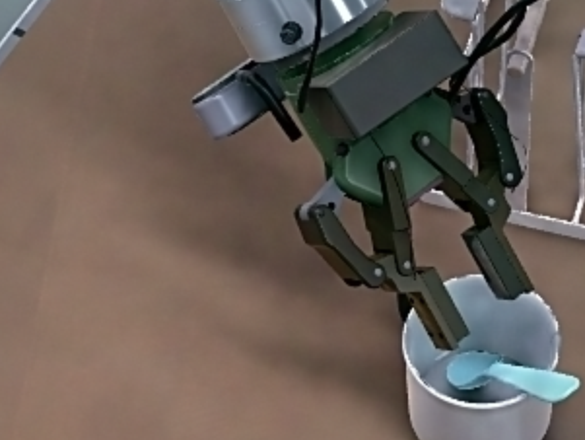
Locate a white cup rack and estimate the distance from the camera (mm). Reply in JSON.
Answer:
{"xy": [514, 63], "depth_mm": 1592}

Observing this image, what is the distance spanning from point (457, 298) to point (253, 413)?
0.151 metres

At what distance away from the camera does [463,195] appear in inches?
60.33

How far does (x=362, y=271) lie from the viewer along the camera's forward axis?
1.499 meters

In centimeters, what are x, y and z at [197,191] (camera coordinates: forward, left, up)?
(176.8, 6.3, 1.9)

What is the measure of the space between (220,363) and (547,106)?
292 mm

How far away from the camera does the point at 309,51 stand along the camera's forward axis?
1469mm

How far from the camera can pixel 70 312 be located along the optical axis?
67.64 inches

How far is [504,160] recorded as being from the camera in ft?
5.044

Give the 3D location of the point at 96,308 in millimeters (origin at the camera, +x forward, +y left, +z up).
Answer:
(1719, 127, -57)

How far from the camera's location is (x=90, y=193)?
1771 millimetres

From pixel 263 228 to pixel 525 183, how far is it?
0.578ft

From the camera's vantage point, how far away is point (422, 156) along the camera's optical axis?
151.6 cm

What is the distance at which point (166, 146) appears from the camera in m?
1.790

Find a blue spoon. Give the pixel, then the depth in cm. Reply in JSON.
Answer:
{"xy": [473, 374], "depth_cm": 165.9}
